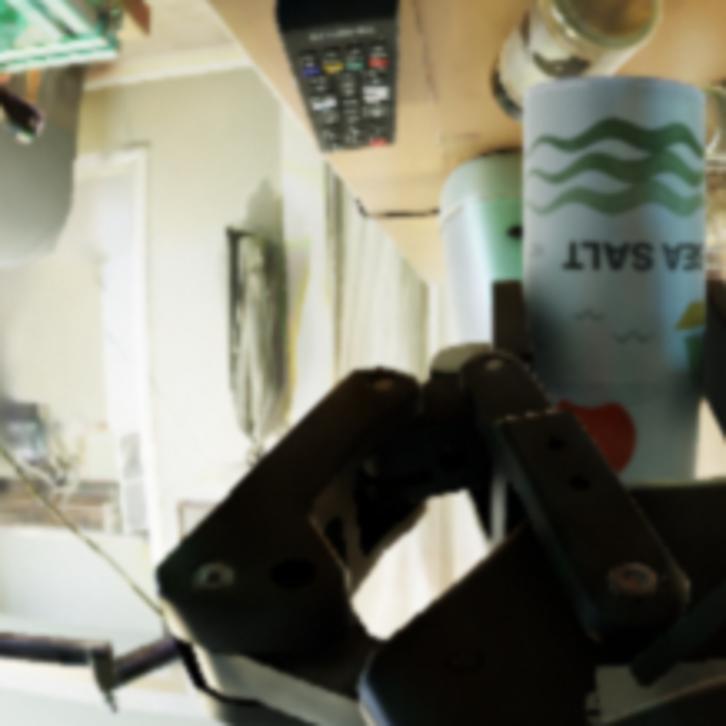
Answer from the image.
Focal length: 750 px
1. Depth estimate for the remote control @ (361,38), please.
25.7 cm
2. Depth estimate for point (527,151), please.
15.0 cm
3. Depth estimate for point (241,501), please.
10.0 cm
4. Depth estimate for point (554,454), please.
9.5 cm
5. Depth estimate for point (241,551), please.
9.1 cm
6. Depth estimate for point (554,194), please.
14.2 cm
